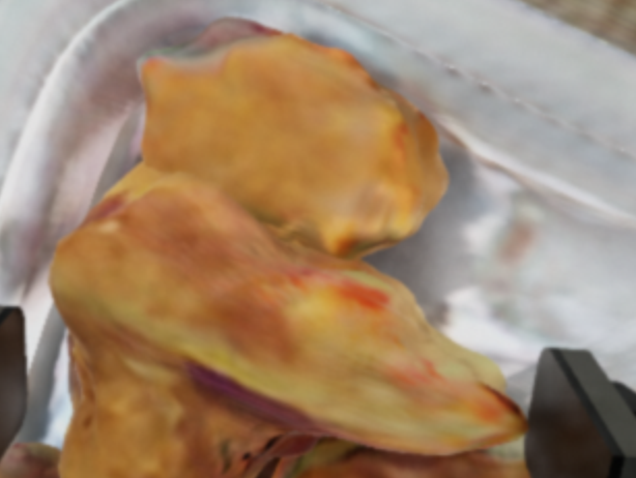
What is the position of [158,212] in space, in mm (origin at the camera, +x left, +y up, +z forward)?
(24, 4, 135)

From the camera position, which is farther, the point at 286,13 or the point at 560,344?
the point at 560,344

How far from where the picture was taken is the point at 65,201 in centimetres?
15.9

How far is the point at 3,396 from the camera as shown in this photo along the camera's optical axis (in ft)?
0.450

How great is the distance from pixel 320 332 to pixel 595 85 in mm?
55

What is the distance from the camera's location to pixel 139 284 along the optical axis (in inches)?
5.09

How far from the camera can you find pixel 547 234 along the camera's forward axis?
0.186 m

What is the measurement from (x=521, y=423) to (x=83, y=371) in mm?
73

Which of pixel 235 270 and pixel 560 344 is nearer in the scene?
pixel 235 270

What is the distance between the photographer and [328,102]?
144mm

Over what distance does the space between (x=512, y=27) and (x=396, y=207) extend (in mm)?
35

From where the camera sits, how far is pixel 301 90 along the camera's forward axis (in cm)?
14.3

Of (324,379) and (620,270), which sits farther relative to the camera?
(620,270)

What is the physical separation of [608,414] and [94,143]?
0.317 feet

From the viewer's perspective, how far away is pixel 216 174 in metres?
0.145

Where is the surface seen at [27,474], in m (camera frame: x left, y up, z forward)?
(0.053, -0.043, 0.160)

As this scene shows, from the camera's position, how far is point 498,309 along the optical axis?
0.191 meters
